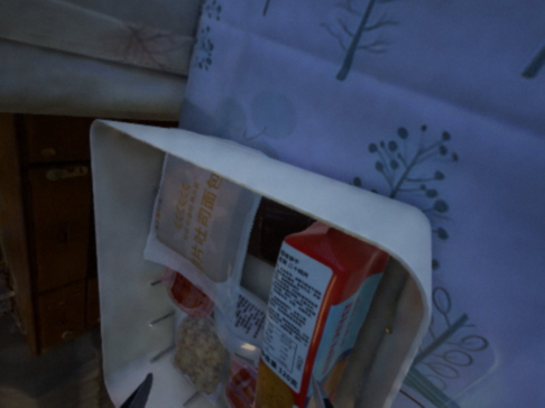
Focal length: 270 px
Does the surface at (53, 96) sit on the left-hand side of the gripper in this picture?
yes
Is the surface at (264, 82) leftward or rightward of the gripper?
The lateral correction needed for the surface at (264, 82) is to the right.
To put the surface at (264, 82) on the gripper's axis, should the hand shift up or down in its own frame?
To aim directly at the surface at (264, 82), the end effector must shift, in its own frame, up.
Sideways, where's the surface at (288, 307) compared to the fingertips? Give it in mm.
The side offset from the fingertips to the surface at (288, 307) works out to 26 mm right.
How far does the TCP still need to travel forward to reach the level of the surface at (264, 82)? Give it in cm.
The along-axis distance from the fingertips to the surface at (264, 82) works out to 14.2 cm.
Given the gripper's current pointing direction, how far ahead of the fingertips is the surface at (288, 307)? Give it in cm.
For the fingertips to be even with the surface at (288, 307), the arm must advance 4.8 cm.
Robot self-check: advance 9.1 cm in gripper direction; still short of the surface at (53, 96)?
yes
